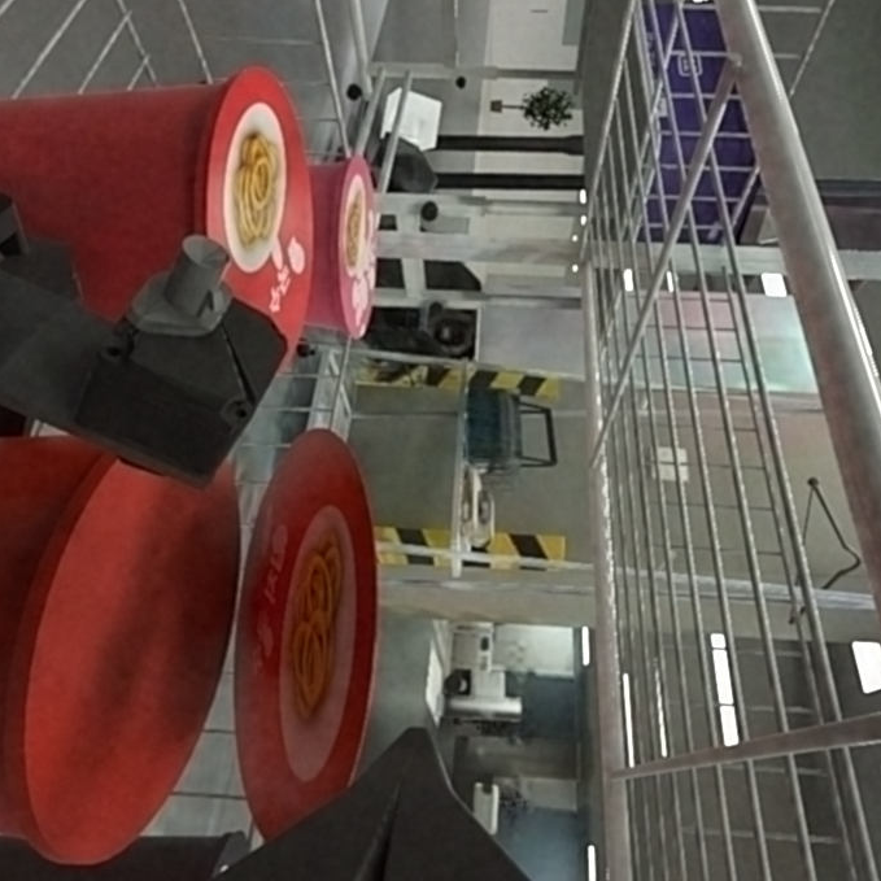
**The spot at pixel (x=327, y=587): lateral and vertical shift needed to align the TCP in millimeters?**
left by 27 mm; up by 16 mm

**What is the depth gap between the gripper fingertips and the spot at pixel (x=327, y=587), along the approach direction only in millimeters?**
approximately 42 mm

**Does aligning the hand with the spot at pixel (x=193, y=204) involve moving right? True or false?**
false

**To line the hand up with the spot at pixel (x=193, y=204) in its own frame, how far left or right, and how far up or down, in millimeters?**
left by 71 mm; up by 116 mm

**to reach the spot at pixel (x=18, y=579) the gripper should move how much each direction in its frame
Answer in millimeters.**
left by 81 mm; up by 33 mm; forward by 9 mm

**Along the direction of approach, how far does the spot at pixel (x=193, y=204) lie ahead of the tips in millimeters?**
approximately 79 mm

